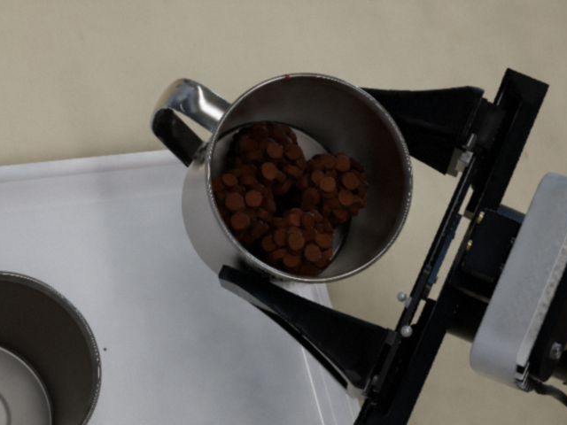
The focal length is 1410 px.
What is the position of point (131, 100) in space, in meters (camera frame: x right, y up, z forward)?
(-0.078, 0.058, 0.723)

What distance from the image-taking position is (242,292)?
1.870ft

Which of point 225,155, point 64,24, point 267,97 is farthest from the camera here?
point 64,24

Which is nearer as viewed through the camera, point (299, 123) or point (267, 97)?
point (267, 97)

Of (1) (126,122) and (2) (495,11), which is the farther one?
(2) (495,11)

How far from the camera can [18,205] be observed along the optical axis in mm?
673

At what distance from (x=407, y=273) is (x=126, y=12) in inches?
7.97

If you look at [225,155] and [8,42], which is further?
[8,42]

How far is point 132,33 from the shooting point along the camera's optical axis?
73.8cm

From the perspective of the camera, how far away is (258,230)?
572 millimetres

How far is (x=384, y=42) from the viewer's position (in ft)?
2.61

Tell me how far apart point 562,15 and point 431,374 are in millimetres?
257

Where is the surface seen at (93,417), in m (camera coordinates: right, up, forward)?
(-0.088, -0.095, 0.648)

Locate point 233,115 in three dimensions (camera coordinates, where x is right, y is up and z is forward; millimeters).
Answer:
(-20, 39, 571)

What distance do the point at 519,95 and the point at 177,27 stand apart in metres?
0.23

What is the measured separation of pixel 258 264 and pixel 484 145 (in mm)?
110

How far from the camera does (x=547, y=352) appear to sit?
48.2 centimetres

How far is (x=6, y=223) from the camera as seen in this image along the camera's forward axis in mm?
668

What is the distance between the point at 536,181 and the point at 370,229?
234 mm

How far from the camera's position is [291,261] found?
0.57 m

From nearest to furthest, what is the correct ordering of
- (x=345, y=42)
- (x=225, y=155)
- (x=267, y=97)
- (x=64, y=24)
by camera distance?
(x=267, y=97) < (x=225, y=155) < (x=64, y=24) < (x=345, y=42)

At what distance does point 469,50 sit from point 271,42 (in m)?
0.12

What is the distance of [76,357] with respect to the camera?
595 mm
